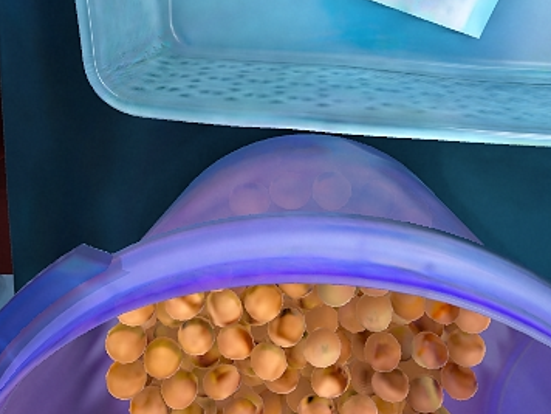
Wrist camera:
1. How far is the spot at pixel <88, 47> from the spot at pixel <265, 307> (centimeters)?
~12.9 cm
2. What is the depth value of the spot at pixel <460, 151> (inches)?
~11.6 in
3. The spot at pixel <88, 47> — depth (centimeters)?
~20.7 cm
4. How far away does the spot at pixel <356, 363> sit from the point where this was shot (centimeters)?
~28.7 cm
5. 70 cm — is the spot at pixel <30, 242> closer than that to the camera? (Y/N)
Y
